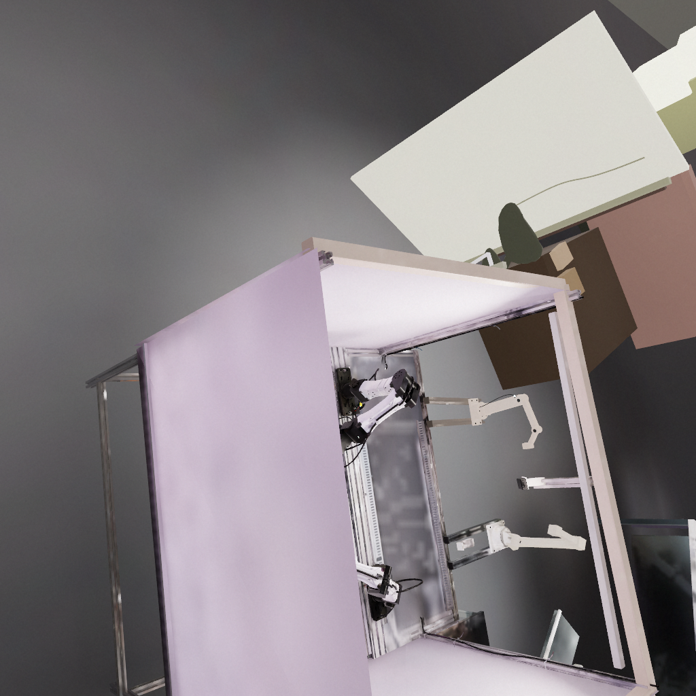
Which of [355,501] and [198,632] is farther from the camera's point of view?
[355,501]

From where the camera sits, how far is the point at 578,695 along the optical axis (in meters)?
1.720

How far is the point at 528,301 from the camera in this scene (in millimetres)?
1974

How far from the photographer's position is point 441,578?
8.235 ft

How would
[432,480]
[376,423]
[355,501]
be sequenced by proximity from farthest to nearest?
1. [432,480]
2. [355,501]
3. [376,423]

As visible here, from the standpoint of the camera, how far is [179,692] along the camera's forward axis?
172.2 cm

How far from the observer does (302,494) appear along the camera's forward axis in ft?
4.075

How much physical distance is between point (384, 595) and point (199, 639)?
1.918 ft

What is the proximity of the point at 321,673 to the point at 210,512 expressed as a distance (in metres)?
0.540

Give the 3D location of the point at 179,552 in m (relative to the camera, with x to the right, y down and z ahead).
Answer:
(-0.506, 0.614, 1.719)

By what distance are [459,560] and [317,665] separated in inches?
59.50

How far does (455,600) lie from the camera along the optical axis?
2.529 metres

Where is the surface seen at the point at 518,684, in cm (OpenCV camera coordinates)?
(54.7, 107.9, 184.2)

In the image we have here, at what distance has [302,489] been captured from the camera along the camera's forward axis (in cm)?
124.2

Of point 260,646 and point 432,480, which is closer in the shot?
point 260,646

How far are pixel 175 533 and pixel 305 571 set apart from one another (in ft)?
2.209

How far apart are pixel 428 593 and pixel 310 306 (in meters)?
1.722

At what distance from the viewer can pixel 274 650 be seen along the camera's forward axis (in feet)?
4.329

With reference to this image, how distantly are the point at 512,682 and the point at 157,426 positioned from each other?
1415 millimetres

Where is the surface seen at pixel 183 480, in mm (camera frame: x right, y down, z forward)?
(-484, 389, 1690)

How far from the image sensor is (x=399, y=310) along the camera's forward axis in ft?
6.197

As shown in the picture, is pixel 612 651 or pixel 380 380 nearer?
pixel 612 651

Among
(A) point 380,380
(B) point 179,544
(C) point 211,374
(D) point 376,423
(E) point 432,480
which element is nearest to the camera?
(C) point 211,374
